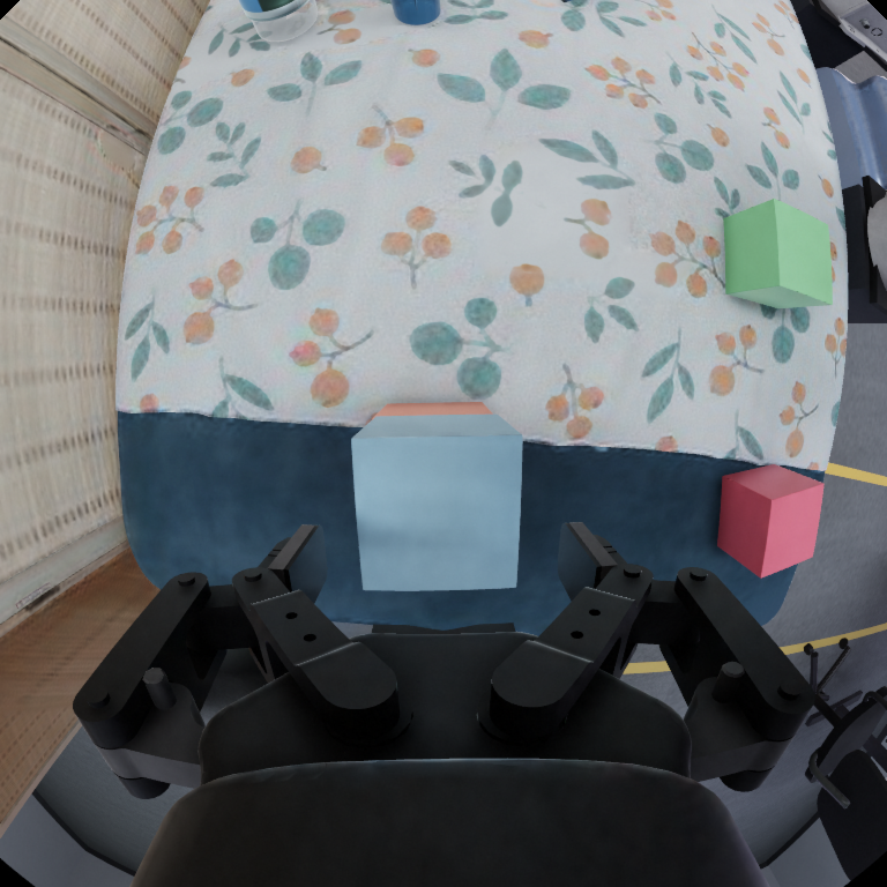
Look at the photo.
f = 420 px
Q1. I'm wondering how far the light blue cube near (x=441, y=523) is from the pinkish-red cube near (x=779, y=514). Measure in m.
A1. ~0.276 m.

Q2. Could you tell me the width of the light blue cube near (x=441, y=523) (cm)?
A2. ~6.9 cm.

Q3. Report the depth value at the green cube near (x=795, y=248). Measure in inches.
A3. ~8.4 in.

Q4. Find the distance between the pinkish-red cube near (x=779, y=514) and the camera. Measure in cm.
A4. ~25.5 cm.

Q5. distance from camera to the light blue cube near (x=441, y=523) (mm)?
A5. ~175 mm.

